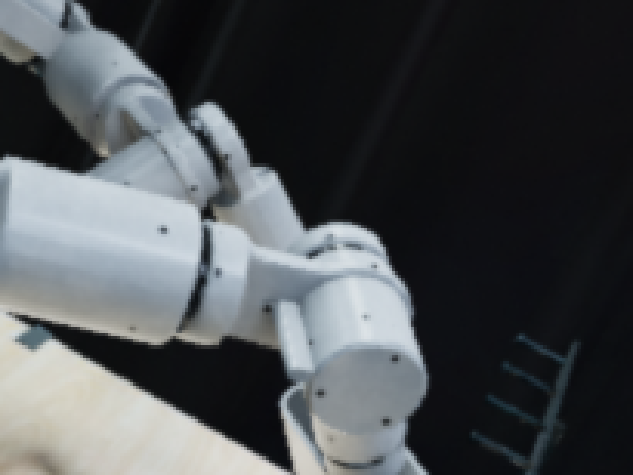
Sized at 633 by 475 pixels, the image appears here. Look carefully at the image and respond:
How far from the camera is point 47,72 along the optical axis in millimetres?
1304

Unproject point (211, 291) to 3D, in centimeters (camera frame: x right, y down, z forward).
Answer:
(-5.0, 2.6, 80.3)

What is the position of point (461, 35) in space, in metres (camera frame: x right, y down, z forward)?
(0.188, -0.263, 2.234)

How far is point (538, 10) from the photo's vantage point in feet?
7.343

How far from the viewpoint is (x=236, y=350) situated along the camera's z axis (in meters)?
2.472

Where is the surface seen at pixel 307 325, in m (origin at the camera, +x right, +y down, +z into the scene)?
(-0.005, 0.043, 0.826)

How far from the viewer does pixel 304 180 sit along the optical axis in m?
2.429

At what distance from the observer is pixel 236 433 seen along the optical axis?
243.7 cm

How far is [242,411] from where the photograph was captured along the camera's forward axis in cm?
243.4

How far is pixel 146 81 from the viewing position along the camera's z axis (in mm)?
1249

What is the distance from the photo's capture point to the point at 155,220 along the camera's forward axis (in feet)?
2.607

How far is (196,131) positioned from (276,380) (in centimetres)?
126.1

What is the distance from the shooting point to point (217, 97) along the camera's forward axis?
93.81 inches
